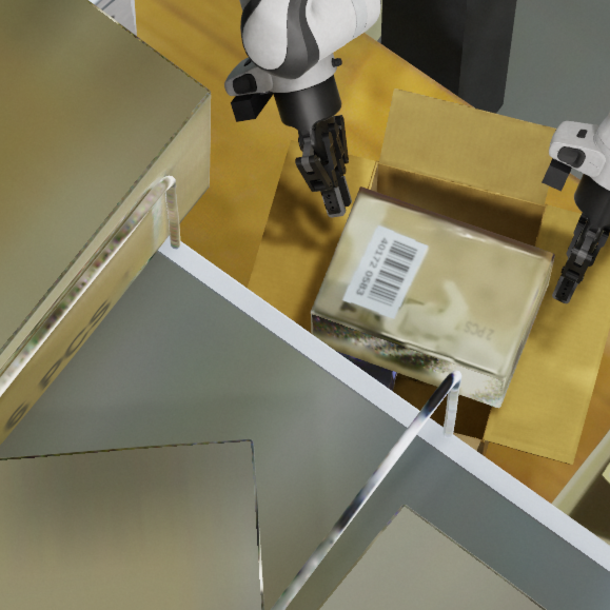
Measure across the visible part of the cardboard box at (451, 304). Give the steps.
Real span ≈ 24.8 cm
Opposite edges: (330, 261), (529, 332)
Span in pixels = √((529 - 330)² + (332 - 261)²) = 211 px
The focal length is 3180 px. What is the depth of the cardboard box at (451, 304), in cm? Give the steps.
Distance from the camera = focal length · real span / span in pixels = 3180 · 24.8 / 211 = 373.8 cm
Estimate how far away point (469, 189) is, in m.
3.909
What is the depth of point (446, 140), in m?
3.876
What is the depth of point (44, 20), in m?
3.215
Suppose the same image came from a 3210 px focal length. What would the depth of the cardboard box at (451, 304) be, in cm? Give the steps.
Distance from the camera = focal length · real span / span in pixels = 3210 · 24.8 / 211 = 377.3 cm
